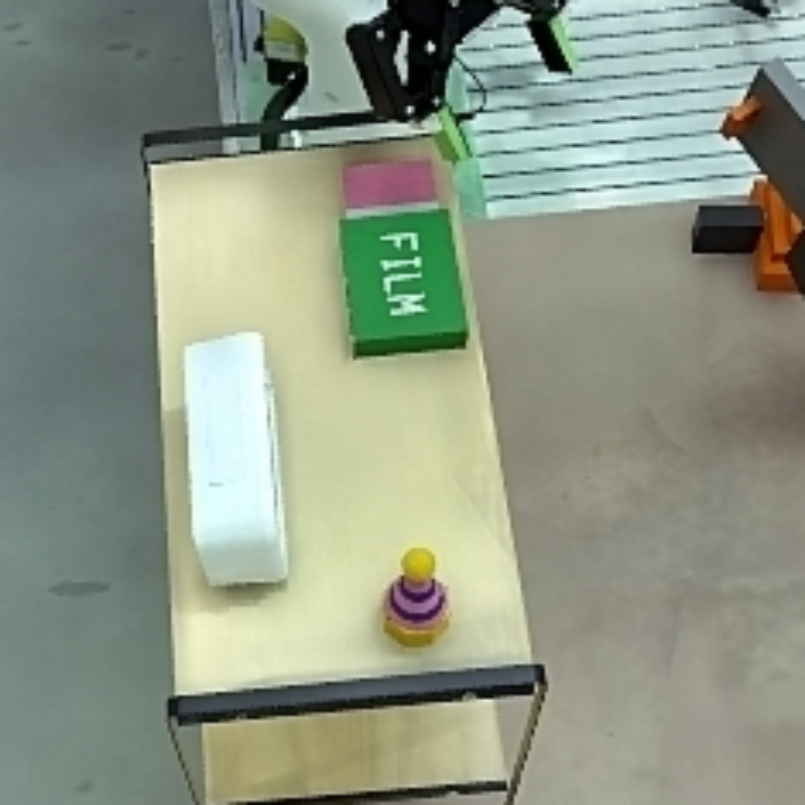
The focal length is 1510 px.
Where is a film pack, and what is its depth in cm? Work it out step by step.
Pixel: (385, 313)
Edge pixels: (346, 290), (458, 277)
Apparent size = sqrt((458 - 346)^2 + (290 - 277)^2) = 113 px
True size: about 6.9 cm
Distance from the camera = focal length * true size / apparent size = 1510 * 6.9 / 113 = 92.2 cm
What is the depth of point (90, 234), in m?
2.502
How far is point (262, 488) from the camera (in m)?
0.804
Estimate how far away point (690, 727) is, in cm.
115.3
